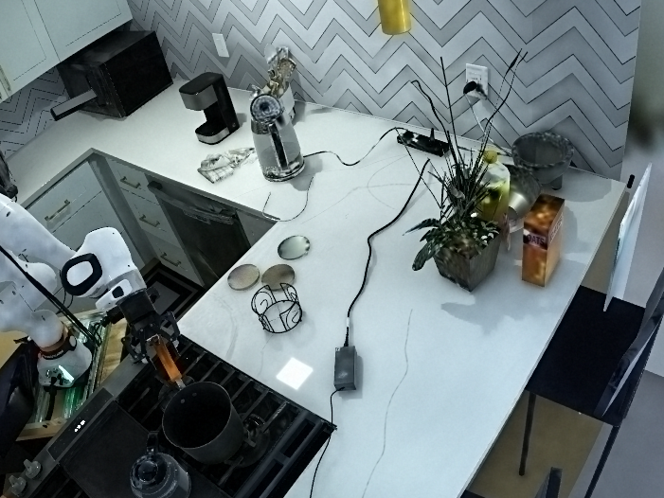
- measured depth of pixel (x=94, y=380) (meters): 1.73
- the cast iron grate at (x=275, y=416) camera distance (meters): 1.26
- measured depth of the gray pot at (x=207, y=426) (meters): 1.27
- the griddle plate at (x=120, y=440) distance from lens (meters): 1.31
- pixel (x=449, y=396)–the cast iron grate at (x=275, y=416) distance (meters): 0.40
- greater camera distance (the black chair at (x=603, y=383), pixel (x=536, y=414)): pixel (x=536, y=414)
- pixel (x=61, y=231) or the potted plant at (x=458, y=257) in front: potted plant at (x=458, y=257)
